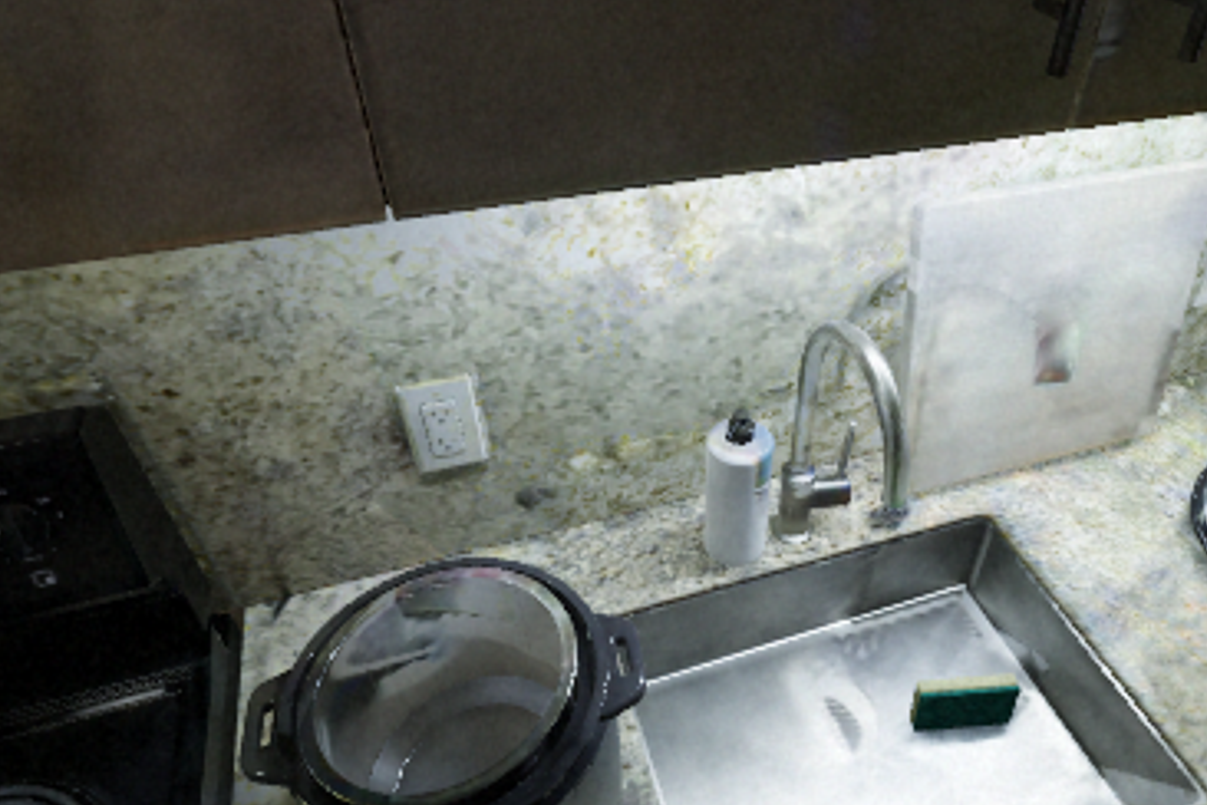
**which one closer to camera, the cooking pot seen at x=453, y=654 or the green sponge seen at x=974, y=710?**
That's the cooking pot.

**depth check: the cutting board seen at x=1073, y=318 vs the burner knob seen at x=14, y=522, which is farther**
The cutting board sits farther back.

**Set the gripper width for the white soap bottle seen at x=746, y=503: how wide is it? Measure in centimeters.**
7.1 cm

